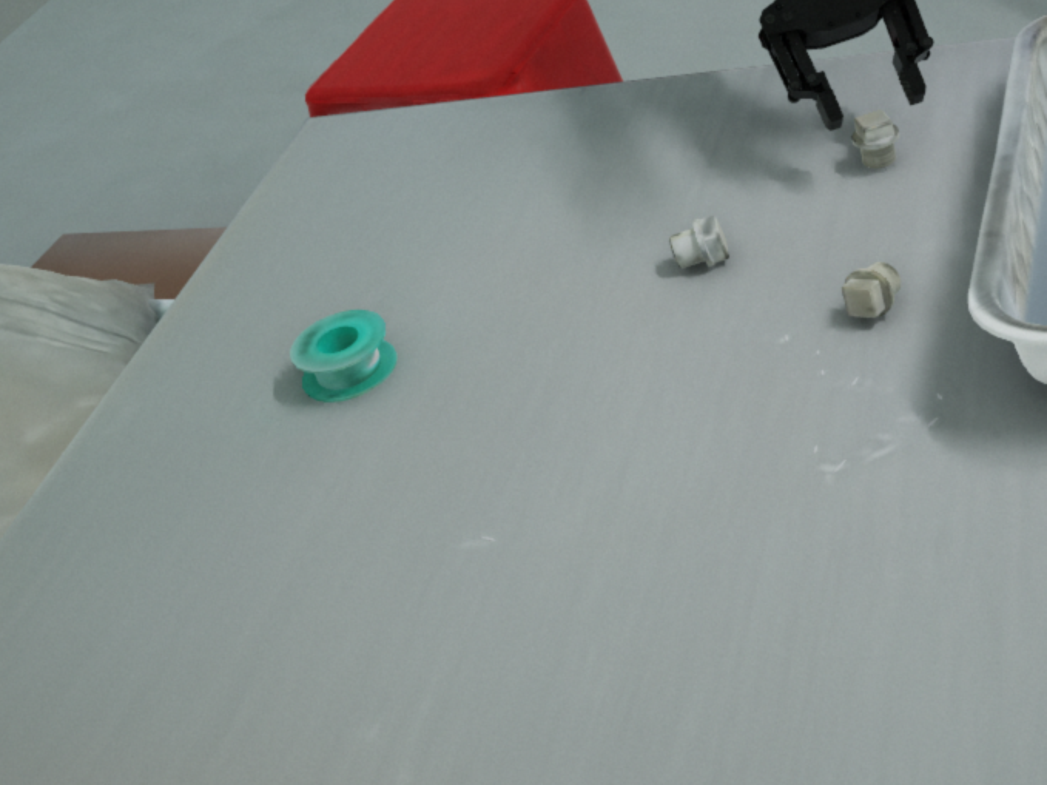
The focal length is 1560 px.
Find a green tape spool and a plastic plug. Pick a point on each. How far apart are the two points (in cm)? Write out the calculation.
Green tape spool: at (352, 364), depth ≈ 86.2 cm
Plastic plug: at (879, 147), depth ≈ 90.3 cm
Offset in the image plane ≈ 32.7 cm
Depth offset = 90.3 − 86.2 = 4.1 cm
Total distance = √(offset in the image plane² + depth offset²) = √(32.7² + 4.1²) = 33.0 cm
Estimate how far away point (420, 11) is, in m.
1.767
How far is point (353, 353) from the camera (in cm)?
86.9
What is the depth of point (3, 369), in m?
1.180
